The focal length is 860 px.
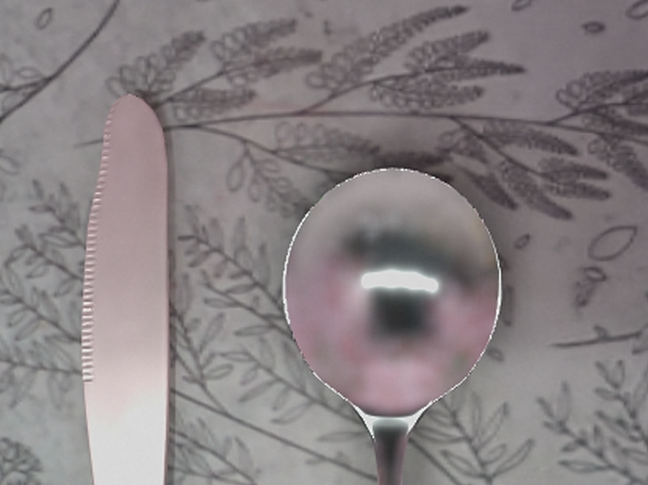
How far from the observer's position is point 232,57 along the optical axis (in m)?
0.150

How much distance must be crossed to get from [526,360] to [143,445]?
0.236ft

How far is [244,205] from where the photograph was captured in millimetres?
154

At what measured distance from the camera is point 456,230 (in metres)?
0.144

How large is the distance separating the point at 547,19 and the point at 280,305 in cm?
6.8

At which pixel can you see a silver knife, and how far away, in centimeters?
(129, 226), 15.3 centimeters

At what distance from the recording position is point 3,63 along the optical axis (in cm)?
15.2

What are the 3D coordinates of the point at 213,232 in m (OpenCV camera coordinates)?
(-0.020, -0.002, 0.155)

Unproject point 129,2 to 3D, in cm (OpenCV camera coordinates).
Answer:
(-3.4, -4.2, 14.9)

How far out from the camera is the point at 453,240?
14.5 centimetres

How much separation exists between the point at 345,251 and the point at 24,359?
2.53 inches

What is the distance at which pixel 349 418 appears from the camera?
0.159 meters

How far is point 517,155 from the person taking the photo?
0.494 feet

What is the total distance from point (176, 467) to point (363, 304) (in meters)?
0.048

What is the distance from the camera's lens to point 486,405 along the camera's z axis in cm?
15.8

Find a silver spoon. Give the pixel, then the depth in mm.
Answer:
(410,263), 151 mm
